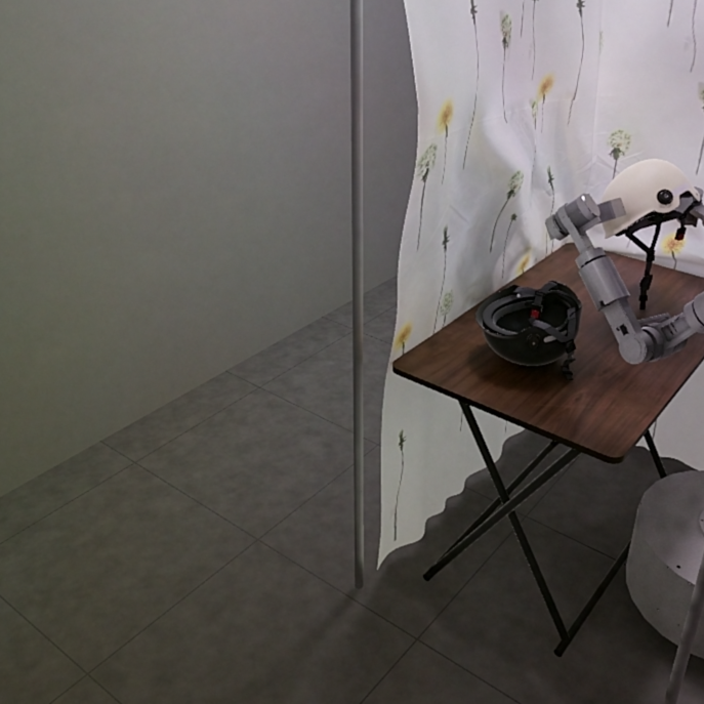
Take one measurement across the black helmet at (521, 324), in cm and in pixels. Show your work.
Physical size ≈ 24.9 cm
Edges: (475, 319), (577, 332)
Size in the image = √((577 − 475)² + (332 − 319)²) = 103 px
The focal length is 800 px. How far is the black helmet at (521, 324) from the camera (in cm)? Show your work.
Distance from the camera = focal length × physical size ÷ size in the image = 800 × 24.9 ÷ 103 = 193.4 cm
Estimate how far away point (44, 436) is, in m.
2.680
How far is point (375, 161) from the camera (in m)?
3.707
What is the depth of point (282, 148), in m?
3.185
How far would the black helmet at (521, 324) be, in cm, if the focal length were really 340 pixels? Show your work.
Distance from the camera = focal length × physical size ÷ size in the image = 340 × 24.9 ÷ 103 = 82.2 cm
